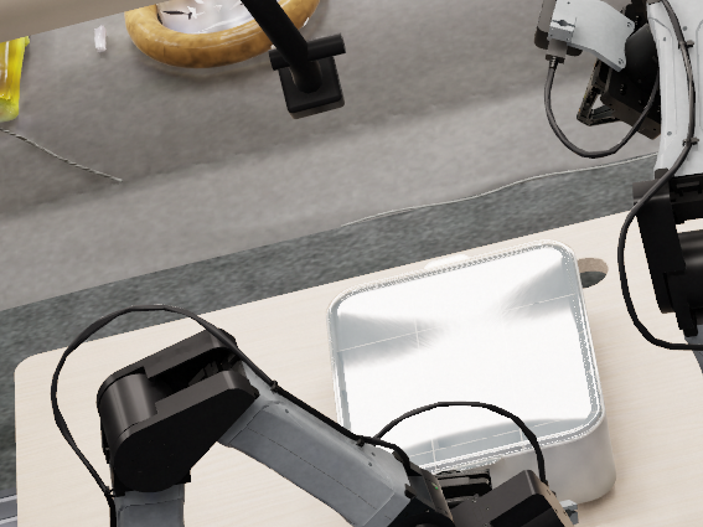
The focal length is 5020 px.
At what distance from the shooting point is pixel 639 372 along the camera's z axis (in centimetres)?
456.0

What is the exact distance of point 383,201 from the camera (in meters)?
5.986

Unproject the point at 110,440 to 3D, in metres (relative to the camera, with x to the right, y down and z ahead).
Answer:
(-0.191, 0.141, 3.988)

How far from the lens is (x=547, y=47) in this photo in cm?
419.3

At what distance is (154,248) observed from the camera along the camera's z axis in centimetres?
602.3

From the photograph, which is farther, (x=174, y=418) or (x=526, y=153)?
(x=526, y=153)

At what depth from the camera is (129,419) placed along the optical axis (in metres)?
3.978

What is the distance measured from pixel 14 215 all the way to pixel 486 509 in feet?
6.943

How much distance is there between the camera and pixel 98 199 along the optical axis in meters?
6.142

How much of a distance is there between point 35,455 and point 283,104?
1589 millimetres

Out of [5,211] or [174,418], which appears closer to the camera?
[174,418]

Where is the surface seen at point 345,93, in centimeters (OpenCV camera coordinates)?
(-0.8, -21.0, 620.0)

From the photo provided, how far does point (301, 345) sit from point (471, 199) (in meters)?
1.240

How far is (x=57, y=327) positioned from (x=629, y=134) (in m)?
1.915

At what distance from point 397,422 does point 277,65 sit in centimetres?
57.2

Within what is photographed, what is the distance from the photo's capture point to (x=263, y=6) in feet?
11.920

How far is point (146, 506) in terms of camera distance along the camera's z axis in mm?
4021

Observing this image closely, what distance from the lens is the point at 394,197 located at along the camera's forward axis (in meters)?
5.987

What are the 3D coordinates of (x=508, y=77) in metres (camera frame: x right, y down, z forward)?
(0.192, -0.227, 6.140)

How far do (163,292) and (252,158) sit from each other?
0.891ft
